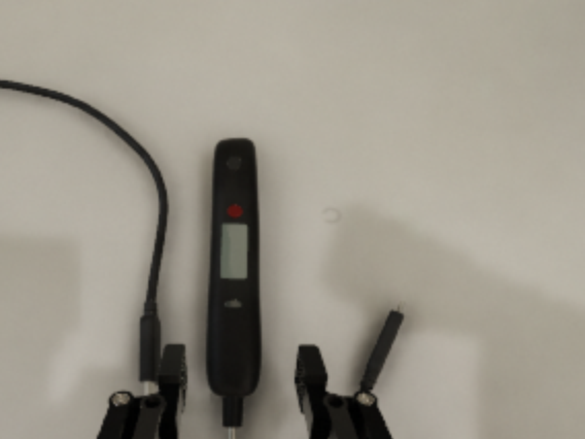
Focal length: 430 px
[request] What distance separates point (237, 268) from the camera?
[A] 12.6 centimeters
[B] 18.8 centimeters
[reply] B
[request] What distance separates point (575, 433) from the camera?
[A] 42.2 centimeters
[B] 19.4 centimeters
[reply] B
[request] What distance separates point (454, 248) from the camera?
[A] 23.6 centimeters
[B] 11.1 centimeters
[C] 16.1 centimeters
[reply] A
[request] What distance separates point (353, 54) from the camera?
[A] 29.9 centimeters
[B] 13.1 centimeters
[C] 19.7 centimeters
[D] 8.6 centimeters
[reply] A
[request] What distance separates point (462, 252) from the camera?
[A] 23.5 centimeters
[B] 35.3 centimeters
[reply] A
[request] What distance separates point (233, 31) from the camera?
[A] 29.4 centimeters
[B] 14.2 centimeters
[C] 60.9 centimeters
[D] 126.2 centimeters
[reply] A
